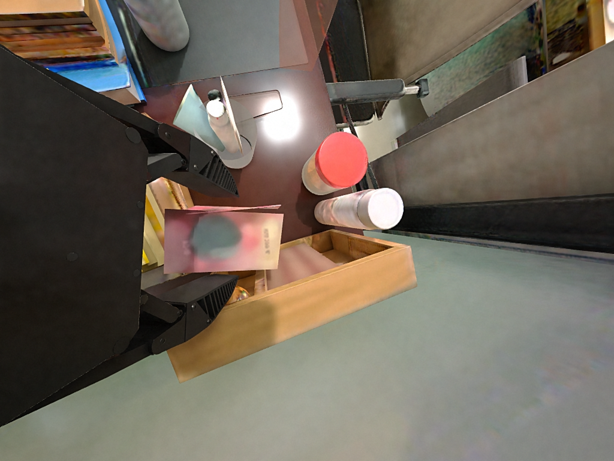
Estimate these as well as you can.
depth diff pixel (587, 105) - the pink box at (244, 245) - 2.7 inches
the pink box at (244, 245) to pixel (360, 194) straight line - 5.2 inches
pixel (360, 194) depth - 8.0 inches
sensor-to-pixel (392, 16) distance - 22.9 inches
